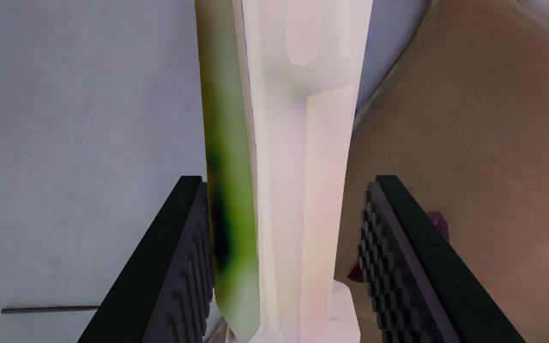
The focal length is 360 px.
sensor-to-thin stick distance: 0.19 m
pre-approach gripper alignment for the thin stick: left by 0.14 m, down by 0.10 m
